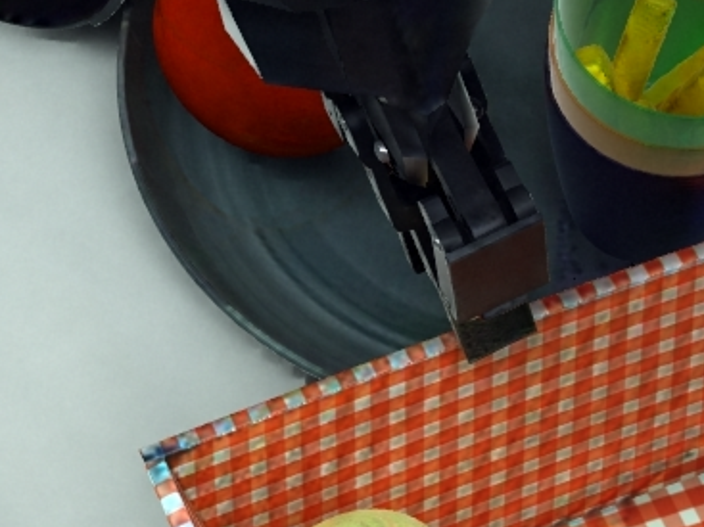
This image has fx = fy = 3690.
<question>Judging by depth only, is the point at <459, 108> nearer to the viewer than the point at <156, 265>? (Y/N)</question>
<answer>Y</answer>
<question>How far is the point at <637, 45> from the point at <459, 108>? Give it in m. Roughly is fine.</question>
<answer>~0.20 metres</answer>
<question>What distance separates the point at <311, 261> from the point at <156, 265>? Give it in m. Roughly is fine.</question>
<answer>~0.05 metres</answer>
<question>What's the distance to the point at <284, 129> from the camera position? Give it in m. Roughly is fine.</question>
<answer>~1.14 metres</answer>
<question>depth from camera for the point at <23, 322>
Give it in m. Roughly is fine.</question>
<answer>~1.16 metres</answer>
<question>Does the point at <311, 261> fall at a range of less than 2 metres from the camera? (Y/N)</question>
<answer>Y</answer>
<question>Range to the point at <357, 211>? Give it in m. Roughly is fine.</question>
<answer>~1.17 metres</answer>
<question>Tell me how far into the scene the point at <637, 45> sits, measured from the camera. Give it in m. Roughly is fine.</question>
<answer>~1.12 metres</answer>
